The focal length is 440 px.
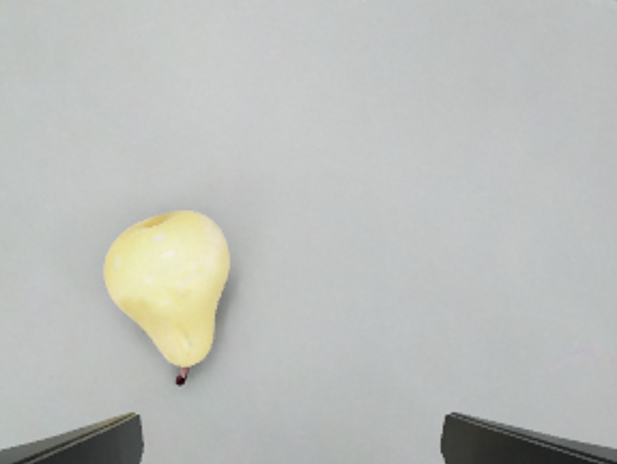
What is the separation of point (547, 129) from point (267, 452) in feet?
0.972

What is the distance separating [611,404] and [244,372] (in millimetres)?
226

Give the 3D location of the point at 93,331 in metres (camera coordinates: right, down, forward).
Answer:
(-0.143, 0.059, 0.289)

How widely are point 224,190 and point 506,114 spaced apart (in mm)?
221

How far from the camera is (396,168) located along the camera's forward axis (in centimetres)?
32.9

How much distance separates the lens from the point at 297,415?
296 millimetres

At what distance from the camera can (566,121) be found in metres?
0.348

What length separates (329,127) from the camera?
32.9 cm

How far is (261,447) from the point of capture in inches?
11.45

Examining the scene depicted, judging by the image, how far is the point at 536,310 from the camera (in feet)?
1.056

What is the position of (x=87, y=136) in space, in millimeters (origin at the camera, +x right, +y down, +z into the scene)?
(-169, -76, 308)

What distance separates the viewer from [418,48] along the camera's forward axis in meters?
0.347

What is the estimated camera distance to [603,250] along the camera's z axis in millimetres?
334
